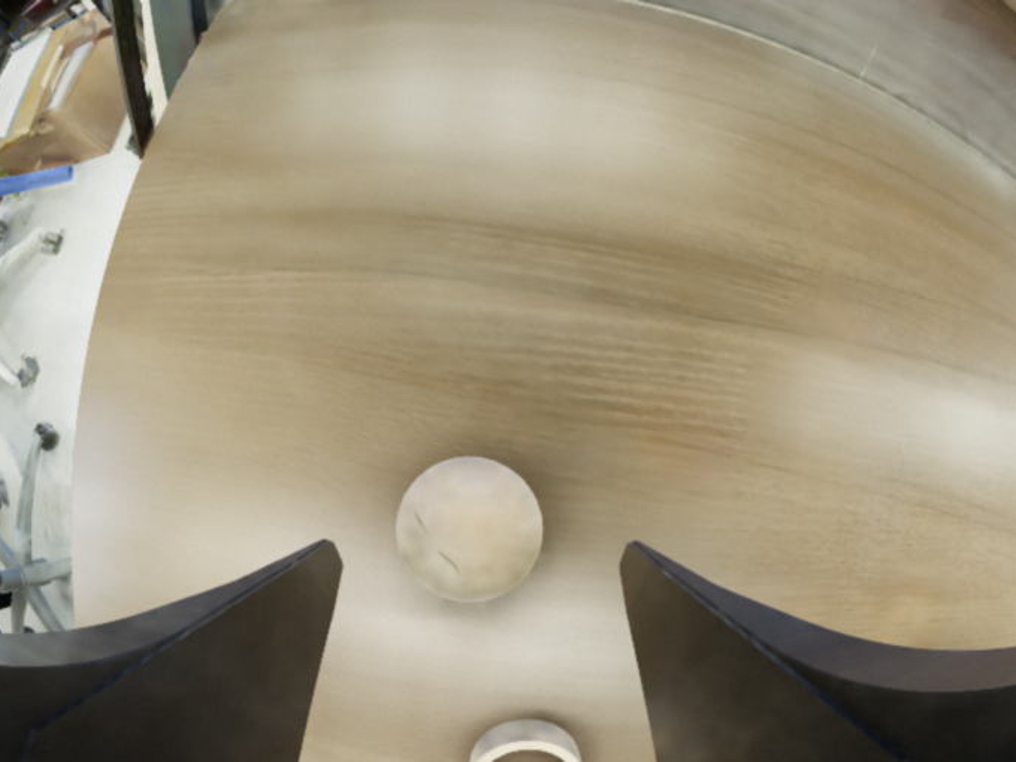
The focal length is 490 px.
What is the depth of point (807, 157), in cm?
16.2
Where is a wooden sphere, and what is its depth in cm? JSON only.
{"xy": [451, 516], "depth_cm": 11.7}
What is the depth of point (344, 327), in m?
0.160
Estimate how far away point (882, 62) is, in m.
0.151
